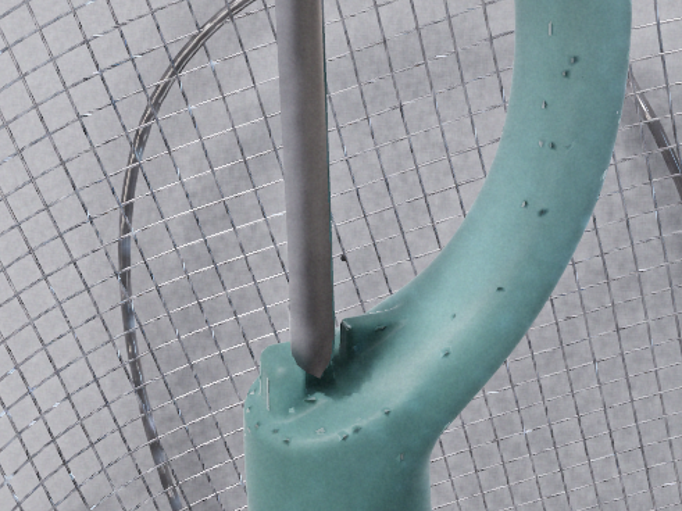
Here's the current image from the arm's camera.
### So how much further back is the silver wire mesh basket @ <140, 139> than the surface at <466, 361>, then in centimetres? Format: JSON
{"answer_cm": 9.3}

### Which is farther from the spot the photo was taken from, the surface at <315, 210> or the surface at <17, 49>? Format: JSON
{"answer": "surface at <17, 49>"}

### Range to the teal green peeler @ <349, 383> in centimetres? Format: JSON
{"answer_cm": 8.4}

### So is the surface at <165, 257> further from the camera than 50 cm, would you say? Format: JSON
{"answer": false}

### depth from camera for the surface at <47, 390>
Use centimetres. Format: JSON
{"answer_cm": 20.4}

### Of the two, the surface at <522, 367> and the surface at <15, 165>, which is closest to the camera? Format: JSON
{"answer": "surface at <15, 165>"}

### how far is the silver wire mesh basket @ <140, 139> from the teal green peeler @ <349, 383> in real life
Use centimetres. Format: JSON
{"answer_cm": 10.4}

